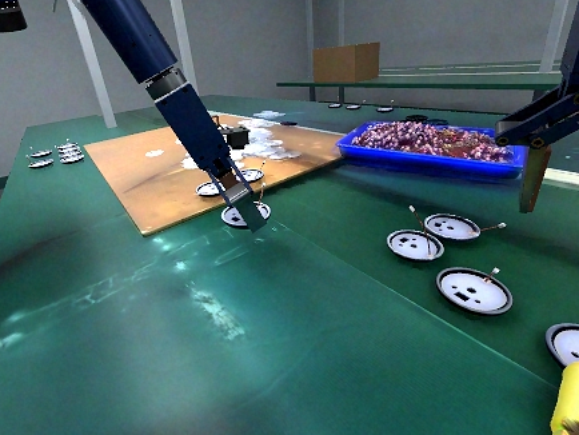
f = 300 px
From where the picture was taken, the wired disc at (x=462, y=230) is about 17.5 inches away.
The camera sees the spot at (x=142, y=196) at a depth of 22.9 inches.
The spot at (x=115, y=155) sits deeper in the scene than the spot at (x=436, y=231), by 16.9 inches.
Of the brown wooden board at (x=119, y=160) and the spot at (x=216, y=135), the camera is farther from the brown wooden board at (x=119, y=160).
